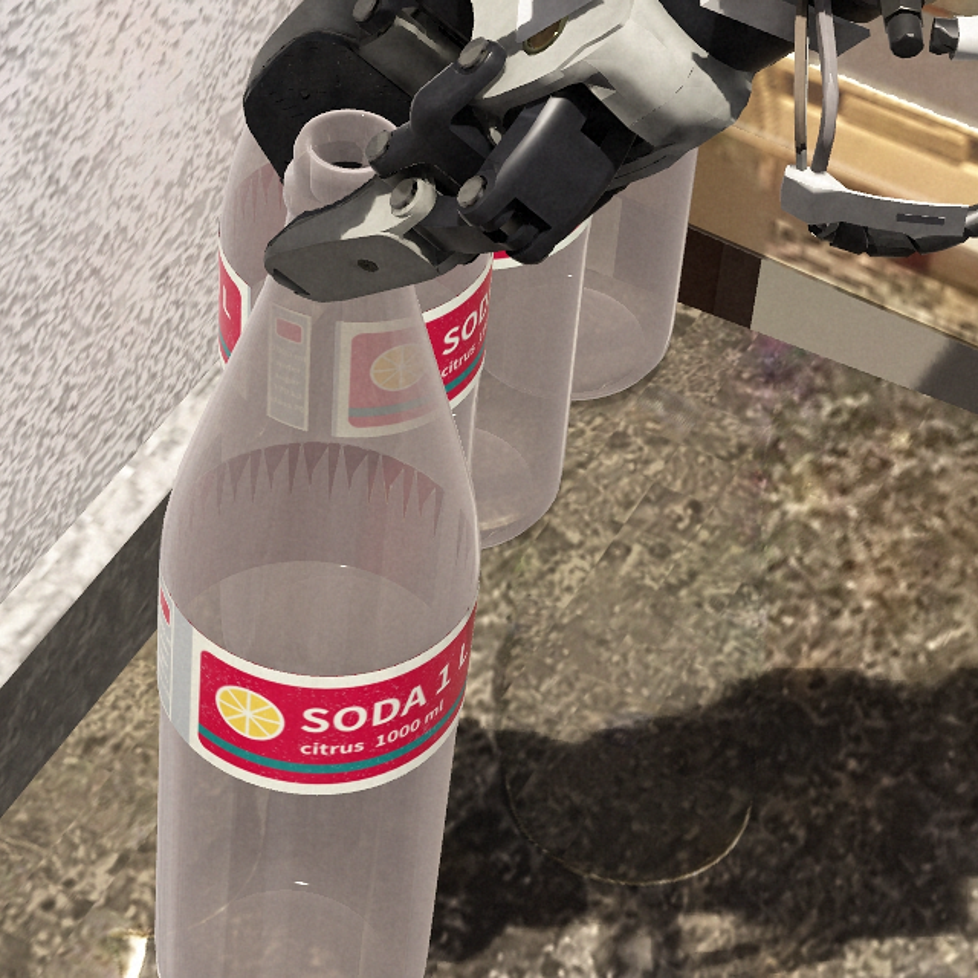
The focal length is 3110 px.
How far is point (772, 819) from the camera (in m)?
1.019
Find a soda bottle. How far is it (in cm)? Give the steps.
Location: (266, 671)
Endpoints: (157, 625), (473, 628)
Size in pixels = √((473 − 157)² + (628 − 625)²) = 316 px
Real size ≈ 8.2 cm
Depth = focal length × real size / size in pixels = 3110 × 8.2 / 316 = 80.7 cm
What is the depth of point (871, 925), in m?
0.988
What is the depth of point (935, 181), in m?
1.163
